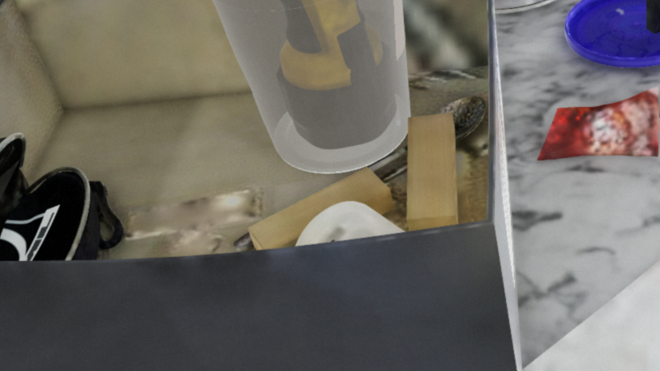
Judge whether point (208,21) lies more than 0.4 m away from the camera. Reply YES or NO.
YES
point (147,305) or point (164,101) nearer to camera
point (147,305)
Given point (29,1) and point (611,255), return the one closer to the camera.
point (611,255)
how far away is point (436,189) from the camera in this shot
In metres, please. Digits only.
0.501
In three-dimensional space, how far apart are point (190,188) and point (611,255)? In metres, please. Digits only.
0.246
